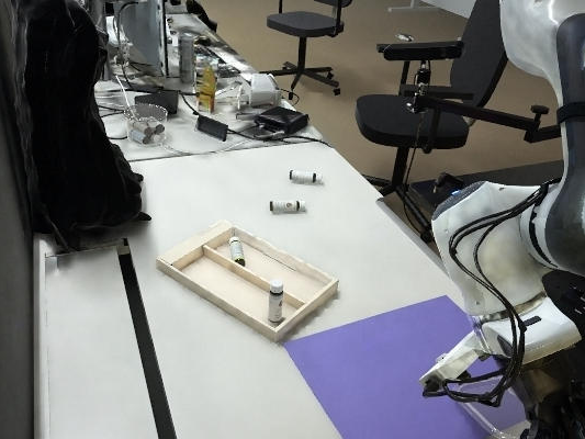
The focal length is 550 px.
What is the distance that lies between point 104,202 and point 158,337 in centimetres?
29.8

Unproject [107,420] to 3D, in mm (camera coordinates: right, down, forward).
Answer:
(-252, 273, 734)

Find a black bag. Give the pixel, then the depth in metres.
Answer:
[49,96], 0.877 metres

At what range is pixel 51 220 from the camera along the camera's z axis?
984 mm

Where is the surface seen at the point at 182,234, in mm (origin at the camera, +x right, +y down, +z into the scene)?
(-225, 30, 1116)

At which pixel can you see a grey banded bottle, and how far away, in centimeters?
(273,311), 89.7 centimeters

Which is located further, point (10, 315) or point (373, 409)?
point (373, 409)

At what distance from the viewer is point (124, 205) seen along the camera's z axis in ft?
3.456

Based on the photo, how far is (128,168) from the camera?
1135mm

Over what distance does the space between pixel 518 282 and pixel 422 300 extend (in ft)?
1.342

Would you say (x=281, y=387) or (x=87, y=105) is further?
(x=87, y=105)

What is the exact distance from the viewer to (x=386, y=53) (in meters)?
1.188

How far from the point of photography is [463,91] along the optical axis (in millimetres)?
2074

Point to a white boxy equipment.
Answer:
(267, 96)

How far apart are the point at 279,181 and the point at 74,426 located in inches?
29.95

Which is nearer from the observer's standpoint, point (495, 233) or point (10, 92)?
point (495, 233)

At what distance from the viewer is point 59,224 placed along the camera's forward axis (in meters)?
0.990

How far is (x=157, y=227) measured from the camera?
1130 millimetres

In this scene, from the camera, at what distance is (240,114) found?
5.380 feet

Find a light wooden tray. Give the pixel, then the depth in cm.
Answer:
(205, 265), 103.3 cm

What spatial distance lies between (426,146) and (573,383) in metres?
1.633
